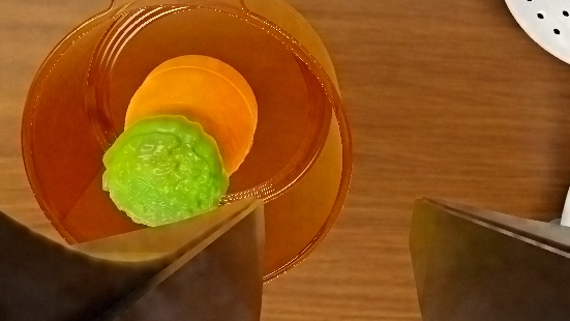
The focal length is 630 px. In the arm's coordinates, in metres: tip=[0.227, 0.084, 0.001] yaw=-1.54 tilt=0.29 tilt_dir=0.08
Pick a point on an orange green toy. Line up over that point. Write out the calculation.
Orange green toy: at (202, 137)
Spot straight below the gripper: (328, 79)
Offset right in the image ≈ -0.032 m
Offset up in the image ≈ -0.004 m
Image right, in the arm's axes = (cos(yaw), sin(yaw)) = (cos(-1.54), sin(-1.54)) = (0.031, -1.000)
Image up, in the arm's axes = (-sin(yaw), cos(yaw)) = (1.000, 0.031)
Move = offset right × image right + offset up × image up = -0.032 × (0.031, -1.000) + (-0.004) × (1.000, 0.031) = (-0.005, 0.032) m
Goal = tip + move = (0.227, 0.084) + (-0.005, 0.032) = (0.222, 0.116) m
Distance to move = √((-0.005)² + 0.032²) = 0.032 m
Lined up already (within 0.02 m)? 0.032 ≥ 0.02, so no
